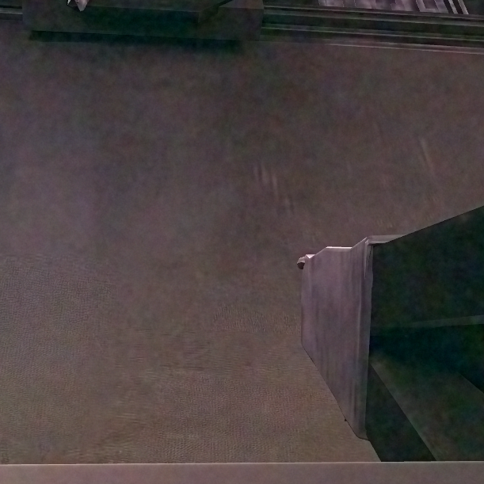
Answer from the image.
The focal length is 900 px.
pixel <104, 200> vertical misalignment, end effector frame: Down 3.2 inches.
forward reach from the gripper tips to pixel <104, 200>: 16.9 inches.
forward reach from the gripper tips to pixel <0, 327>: 13.0 inches.
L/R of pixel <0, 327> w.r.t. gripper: Left.
